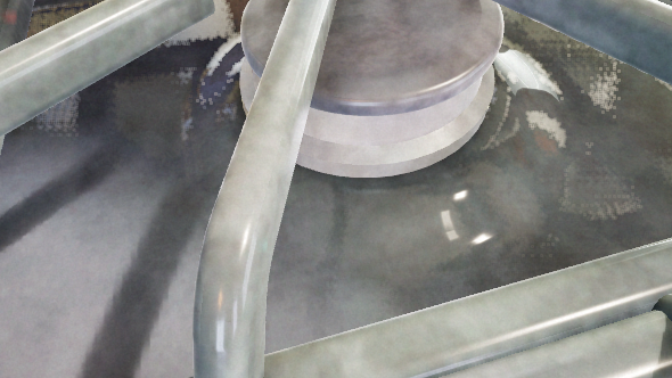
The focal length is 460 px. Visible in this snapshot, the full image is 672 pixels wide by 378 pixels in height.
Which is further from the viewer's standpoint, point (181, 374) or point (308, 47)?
point (181, 374)

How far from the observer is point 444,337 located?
0.075 m

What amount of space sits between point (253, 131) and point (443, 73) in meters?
0.071

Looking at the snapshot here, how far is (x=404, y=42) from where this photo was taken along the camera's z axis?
131 mm

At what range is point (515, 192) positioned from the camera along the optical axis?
14.4cm

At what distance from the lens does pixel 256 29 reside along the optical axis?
14.0cm

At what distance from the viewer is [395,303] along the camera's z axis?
12.6 cm

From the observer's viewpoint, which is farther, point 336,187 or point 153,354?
point 336,187

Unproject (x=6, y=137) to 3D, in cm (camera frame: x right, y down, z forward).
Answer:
(-12.0, -1.9, 16.7)

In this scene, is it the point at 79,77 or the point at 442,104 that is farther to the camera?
the point at 442,104

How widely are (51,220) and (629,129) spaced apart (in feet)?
0.654

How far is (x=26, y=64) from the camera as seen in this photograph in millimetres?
84

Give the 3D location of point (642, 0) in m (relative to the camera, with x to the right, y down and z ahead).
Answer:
(0.062, -0.038, 0.094)

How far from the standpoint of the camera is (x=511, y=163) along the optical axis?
0.484 ft

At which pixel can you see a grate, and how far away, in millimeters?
[240,292], 59 millimeters

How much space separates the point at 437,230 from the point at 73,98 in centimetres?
14.8

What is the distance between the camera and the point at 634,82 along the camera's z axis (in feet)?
0.598
